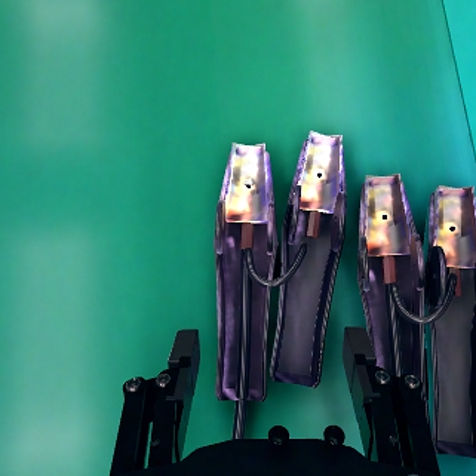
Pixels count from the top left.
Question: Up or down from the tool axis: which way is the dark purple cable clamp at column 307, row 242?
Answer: Shift up.

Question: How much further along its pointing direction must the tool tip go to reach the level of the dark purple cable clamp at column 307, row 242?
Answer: 1.9 in.

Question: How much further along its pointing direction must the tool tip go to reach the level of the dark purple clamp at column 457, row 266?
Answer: 1.3 in.

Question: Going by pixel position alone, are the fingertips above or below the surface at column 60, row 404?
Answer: In the image, the fingertips are above the surface at column 60, row 404.

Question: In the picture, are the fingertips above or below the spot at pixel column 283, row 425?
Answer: In the picture, the fingertips are above the spot at pixel column 283, row 425.

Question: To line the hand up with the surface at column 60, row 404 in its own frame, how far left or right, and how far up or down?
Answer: Move 3.8 in left and 1.6 in down.

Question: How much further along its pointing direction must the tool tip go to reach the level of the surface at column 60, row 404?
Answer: 0.3 in.

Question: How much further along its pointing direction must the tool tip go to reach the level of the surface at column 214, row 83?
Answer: 4.0 in.

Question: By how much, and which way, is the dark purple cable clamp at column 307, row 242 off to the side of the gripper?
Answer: 0.7 in right, roughly.

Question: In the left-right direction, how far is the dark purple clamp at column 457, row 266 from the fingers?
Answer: It comes to 3.5 in right.

